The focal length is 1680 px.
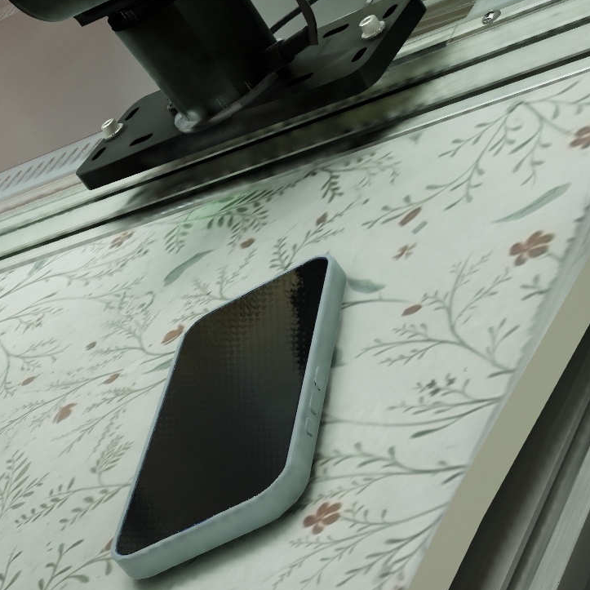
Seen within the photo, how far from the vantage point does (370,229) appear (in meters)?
0.665

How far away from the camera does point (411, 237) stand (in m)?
0.636

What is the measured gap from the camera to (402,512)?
0.495 m

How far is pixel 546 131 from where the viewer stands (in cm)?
63.6

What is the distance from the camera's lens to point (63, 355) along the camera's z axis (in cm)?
76.2

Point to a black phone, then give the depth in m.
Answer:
(255, 350), 0.617 m

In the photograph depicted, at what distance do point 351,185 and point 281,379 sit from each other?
0.150 metres

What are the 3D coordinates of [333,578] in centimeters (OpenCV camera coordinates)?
(1.1, 8.3, 49.0)

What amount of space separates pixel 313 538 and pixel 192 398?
0.117 metres

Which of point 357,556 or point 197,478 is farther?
point 197,478

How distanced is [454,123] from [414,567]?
27.1 centimetres

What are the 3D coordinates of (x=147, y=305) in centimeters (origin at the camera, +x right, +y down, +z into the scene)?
(-6.6, 0.5, 74.7)

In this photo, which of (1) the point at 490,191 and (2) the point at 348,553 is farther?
(1) the point at 490,191

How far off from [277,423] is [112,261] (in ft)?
0.913

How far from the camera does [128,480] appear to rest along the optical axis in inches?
24.50

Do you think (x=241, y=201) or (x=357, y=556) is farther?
(x=241, y=201)

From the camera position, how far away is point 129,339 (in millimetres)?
728

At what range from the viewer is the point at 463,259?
596mm
